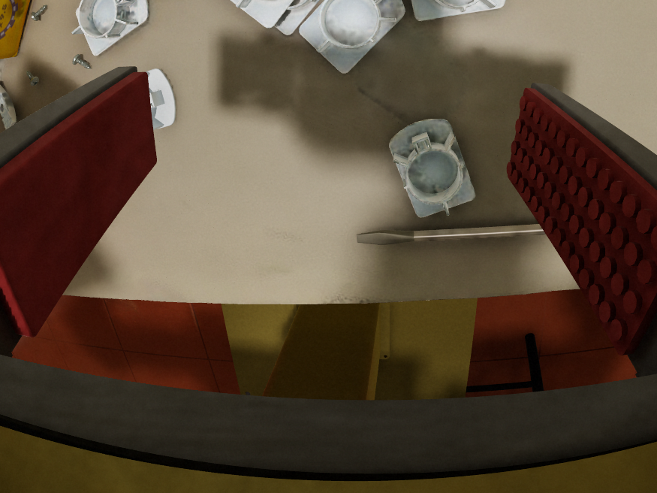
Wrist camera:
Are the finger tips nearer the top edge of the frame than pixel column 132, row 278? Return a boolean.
true

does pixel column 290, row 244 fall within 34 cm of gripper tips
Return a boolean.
true

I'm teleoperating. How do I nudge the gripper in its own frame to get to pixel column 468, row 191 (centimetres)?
6.0 cm to the right, 6.5 cm down, 7.9 cm forward

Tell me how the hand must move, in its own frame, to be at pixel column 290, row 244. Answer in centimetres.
2.3 cm to the left, 10.0 cm down, 8.8 cm forward

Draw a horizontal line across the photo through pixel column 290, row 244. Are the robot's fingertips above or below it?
above

